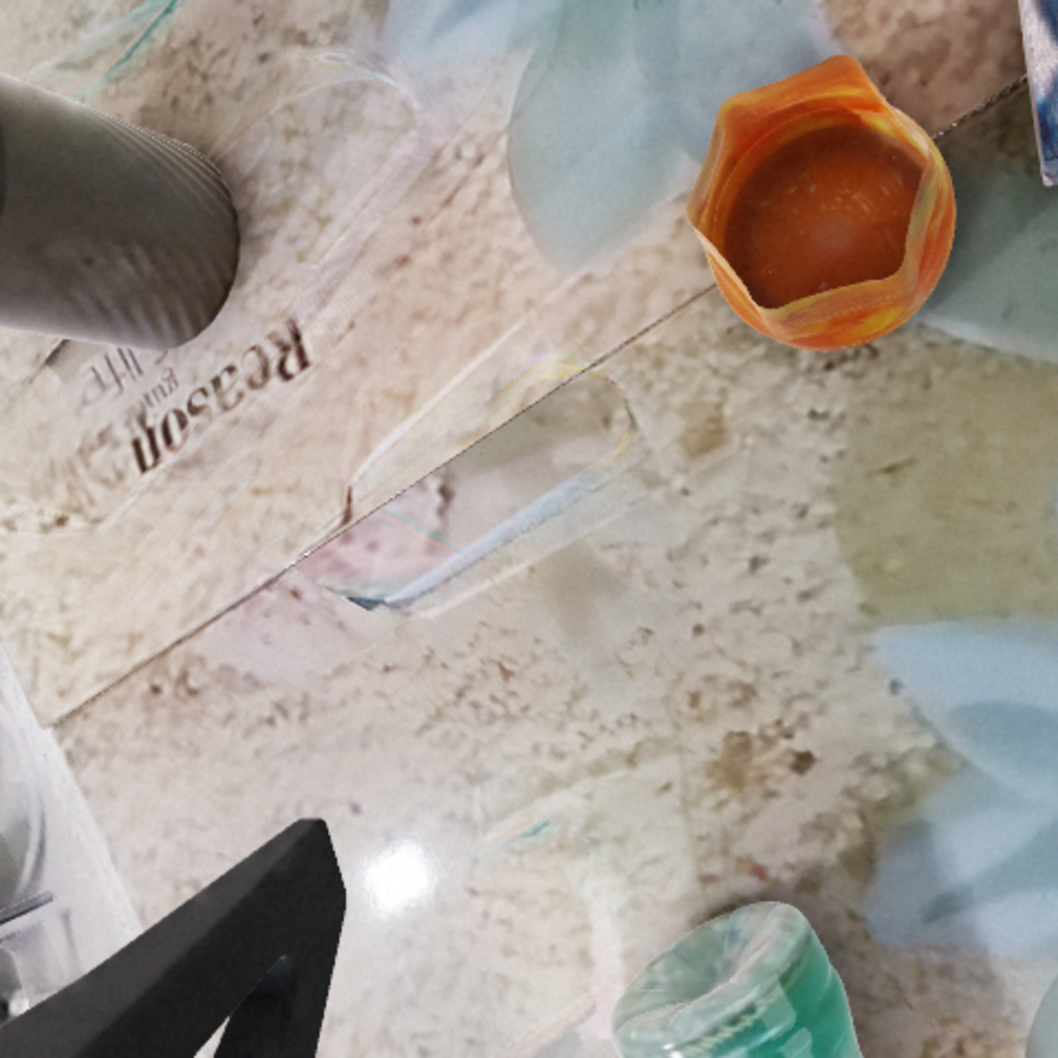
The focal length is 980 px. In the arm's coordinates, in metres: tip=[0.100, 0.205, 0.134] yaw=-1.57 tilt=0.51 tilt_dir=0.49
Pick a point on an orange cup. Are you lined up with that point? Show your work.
Orange cup: pixel (794, 203)
Spot straight below the gripper: (864, 612)
Offset right in the image ≈ -0.017 m
Offset up in the image ≈ 0.123 m
Image right, in the arm's axes = (cos(yaw), sin(yaw)) = (cos(-1.57), sin(-1.57)) = (0.001, -1.000)
Image up, in the arm's axes = (-sin(yaw), cos(yaw)) = (1.000, 0.001)
Move = offset right × image right + offset up × image up = -0.017 × (0.001, -1.000) + 0.123 × (1.000, 0.001) = (0.123, 0.017) m
New position = tip + move = (0.100, 0.205) + (0.123, 0.017) = (0.223, 0.222) m
Length of the move = √(0.123² + 0.017²) = 0.124 m
Lined up (within 0.02 m)? 0.124 ≥ 0.02, so no
